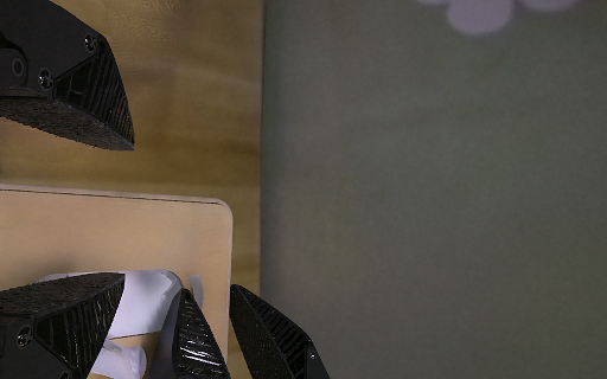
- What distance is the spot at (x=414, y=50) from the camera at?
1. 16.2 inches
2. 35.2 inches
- 1
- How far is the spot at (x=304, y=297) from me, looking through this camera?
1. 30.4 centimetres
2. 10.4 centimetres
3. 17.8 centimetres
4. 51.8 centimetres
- 4
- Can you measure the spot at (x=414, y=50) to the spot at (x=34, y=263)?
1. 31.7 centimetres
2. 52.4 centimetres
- 1
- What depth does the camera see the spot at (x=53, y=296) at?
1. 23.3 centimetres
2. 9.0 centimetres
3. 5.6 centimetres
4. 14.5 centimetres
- 4
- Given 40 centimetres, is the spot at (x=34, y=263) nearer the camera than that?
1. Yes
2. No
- 1
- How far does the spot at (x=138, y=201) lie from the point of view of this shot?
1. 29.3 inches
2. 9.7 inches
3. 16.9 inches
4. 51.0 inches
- 2
